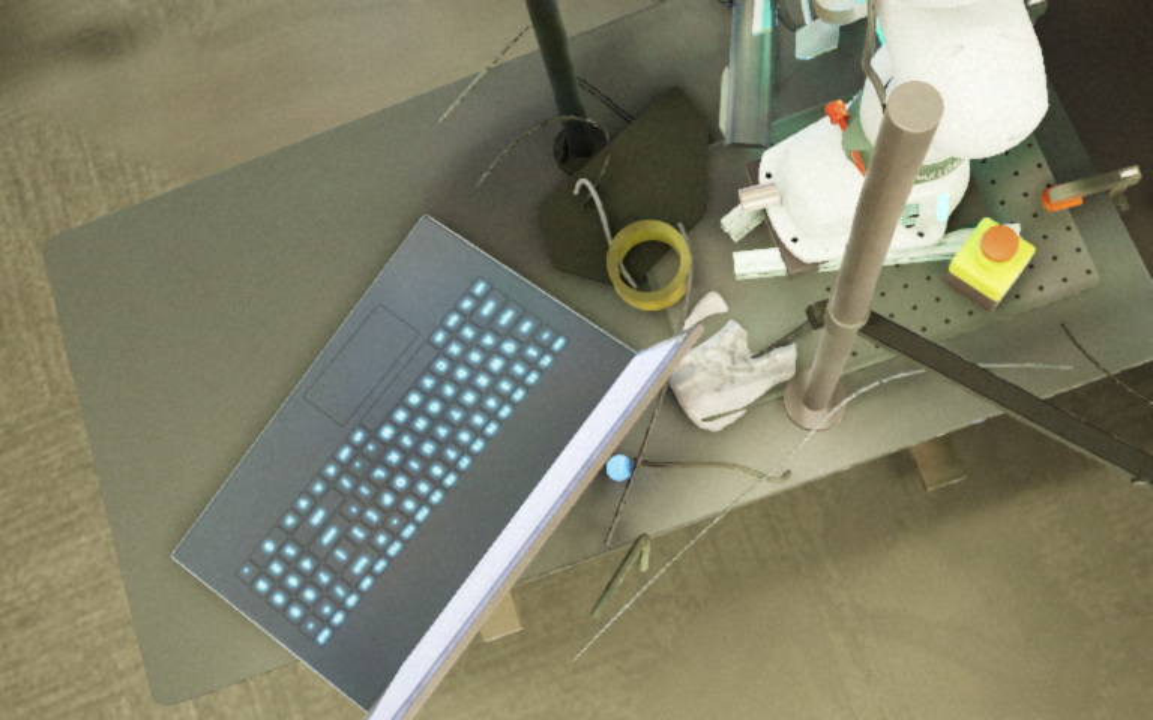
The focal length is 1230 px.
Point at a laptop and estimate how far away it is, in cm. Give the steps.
Position in the image: (335, 485)
Opposite edges: (295, 655), (558, 301)
Apparent size = sqrt((558 - 295)^2 + (655 - 301)^2) = 441 px
Real size: about 48.3 cm
Distance from the camera = focal length * real size / apparent size = 1230 * 48.3 / 441 = 134.7 cm
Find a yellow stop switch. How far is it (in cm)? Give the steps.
Position in the image: (991, 263)
Opposite edges: (963, 244), (1013, 282)
Apparent size = sqrt((1013 - 963)^2 + (282 - 244)^2) = 63 px
Real size: about 6.3 cm
Distance from the camera = focal length * real size / apparent size = 1230 * 6.3 / 63 = 123.0 cm
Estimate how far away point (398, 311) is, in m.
1.403
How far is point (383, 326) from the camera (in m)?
1.401
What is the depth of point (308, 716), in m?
2.207
